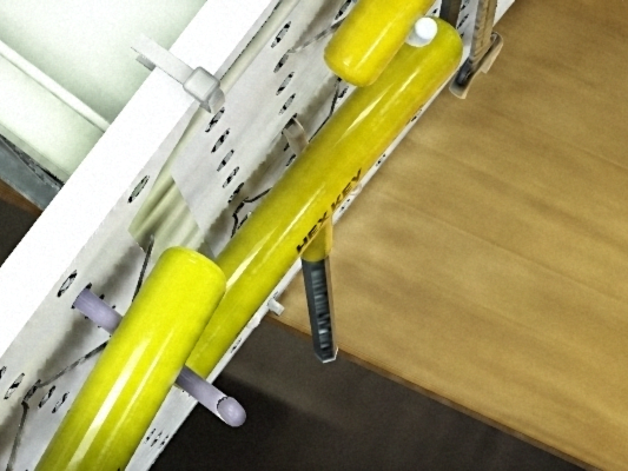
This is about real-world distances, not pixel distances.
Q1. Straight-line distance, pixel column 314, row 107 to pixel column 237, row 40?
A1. about 0.160 meters

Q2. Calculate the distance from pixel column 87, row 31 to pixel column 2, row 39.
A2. about 0.019 meters

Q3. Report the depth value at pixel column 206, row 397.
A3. about 0.421 meters

